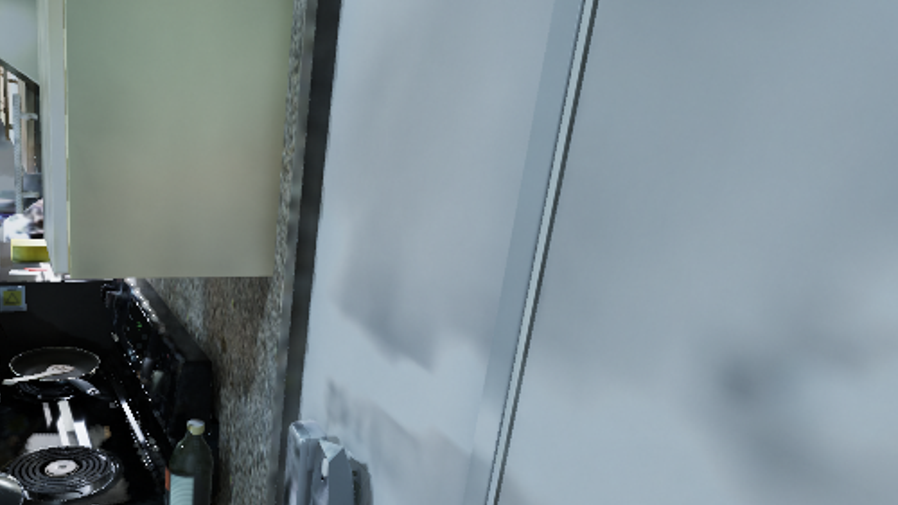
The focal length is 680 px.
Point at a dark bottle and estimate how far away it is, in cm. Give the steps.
Position in the image: (193, 477)
Endpoints: (165, 487), (211, 489)
Apparent size = sqrt((211 - 165)^2 + (489 - 487)^2) = 46 px
Actual size ≈ 8.4 cm
Distance from the camera = focal length * actual size / apparent size = 680 * 8.4 / 46 = 124.2 cm
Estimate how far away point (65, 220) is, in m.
0.920
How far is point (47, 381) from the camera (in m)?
1.694
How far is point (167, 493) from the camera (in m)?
1.277
